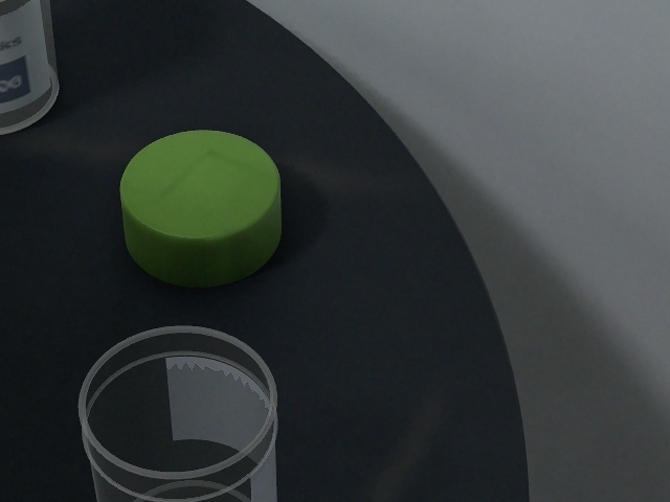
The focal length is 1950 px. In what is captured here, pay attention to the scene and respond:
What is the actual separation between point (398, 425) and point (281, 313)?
56 millimetres

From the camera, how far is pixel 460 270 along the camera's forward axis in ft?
1.984

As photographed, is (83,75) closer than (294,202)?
No

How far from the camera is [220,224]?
23.08 inches

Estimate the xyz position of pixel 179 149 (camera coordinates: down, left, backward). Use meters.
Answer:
(-0.032, 0.049, -0.610)

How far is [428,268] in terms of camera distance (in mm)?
605

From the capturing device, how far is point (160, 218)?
0.588 meters

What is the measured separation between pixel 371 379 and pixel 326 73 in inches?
5.49

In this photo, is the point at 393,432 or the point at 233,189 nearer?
the point at 393,432

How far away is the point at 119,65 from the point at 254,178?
0.098m

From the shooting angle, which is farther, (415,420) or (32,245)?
(32,245)

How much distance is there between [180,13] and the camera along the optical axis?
694 mm

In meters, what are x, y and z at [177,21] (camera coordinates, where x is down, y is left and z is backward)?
(-0.082, 0.056, -0.691)

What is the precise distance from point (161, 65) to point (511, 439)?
0.654 feet

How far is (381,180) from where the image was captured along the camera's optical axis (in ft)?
2.077

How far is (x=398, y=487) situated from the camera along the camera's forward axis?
21.46 inches

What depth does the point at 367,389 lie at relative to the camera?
0.570m
